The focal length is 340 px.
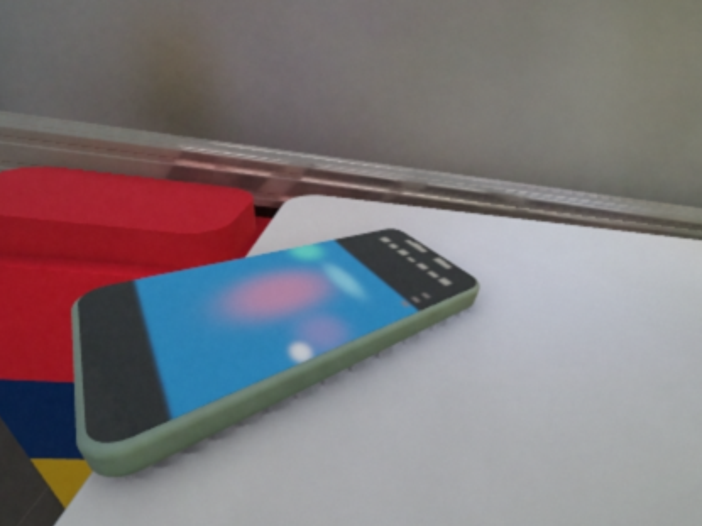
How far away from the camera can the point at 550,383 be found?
0.448 feet

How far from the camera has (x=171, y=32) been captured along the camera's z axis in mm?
437

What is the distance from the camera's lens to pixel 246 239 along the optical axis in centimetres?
42.1

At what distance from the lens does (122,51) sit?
45.5 centimetres

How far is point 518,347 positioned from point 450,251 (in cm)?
9.3

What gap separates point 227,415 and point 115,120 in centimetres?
50.9

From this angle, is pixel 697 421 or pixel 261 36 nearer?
pixel 697 421

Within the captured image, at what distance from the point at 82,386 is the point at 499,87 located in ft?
1.560

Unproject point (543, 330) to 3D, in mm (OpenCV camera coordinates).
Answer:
(103, 36, 165)

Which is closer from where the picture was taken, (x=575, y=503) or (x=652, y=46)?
(x=575, y=503)

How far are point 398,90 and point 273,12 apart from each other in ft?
0.529

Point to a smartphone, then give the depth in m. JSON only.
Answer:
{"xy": [158, 396], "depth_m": 0.117}

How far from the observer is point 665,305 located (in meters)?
0.186

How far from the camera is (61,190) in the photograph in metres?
0.415

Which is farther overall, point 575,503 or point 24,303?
point 24,303

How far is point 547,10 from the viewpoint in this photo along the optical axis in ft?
1.179

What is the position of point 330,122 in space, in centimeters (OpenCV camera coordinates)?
(-1.9, -18.5, 46.2)

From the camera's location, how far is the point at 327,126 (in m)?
0.465
